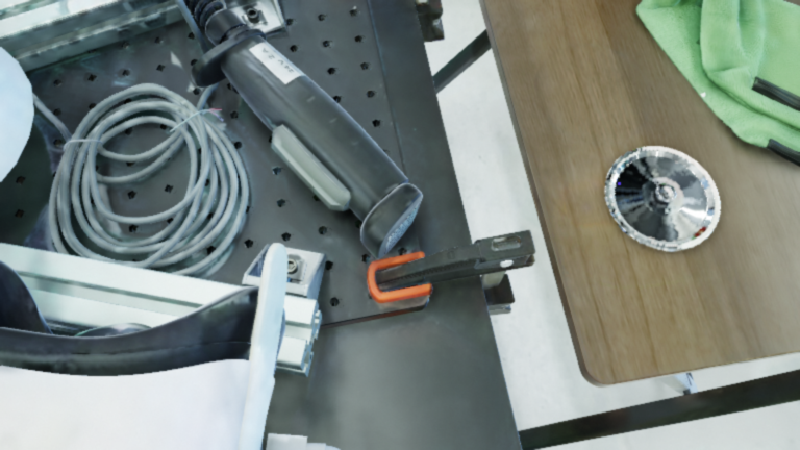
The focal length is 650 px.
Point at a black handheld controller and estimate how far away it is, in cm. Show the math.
Pixel: (285, 89)
Edge pixels: (272, 140), (321, 89)
Span in pixels = √((321 - 272)² + (140 - 89)²) = 71 px
Actual span ≈ 4.8 cm
Distance = focal length · actual span / span in pixels = 650 · 4.8 / 71 = 43.9 cm
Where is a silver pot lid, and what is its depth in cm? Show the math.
Pixel: (655, 208)
Edge pixels: (620, 156), (704, 240)
Span in pixels = √((704 - 620)² + (240 - 156)²) = 119 px
Actual span ≈ 9.8 cm
Distance = focal length · actual span / span in pixels = 650 · 9.8 / 119 = 53.5 cm
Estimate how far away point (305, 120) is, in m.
0.414
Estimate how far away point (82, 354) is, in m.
0.247
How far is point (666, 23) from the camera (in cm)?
62.0
